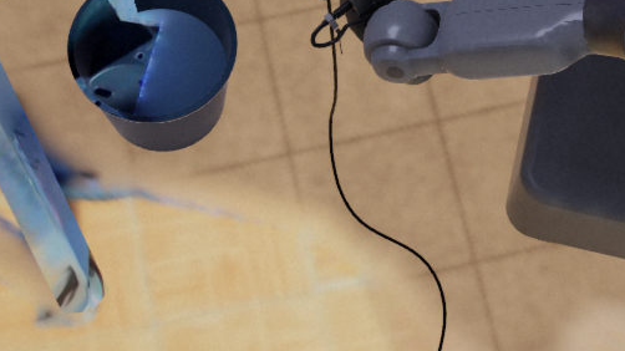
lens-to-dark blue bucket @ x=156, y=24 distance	2.56 m
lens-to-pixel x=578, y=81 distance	2.36 m
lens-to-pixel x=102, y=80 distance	2.52 m
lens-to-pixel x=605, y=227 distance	2.33 m
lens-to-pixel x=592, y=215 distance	2.30 m
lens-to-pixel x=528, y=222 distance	2.40 m
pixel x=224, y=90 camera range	2.50 m
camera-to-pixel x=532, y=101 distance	2.39 m
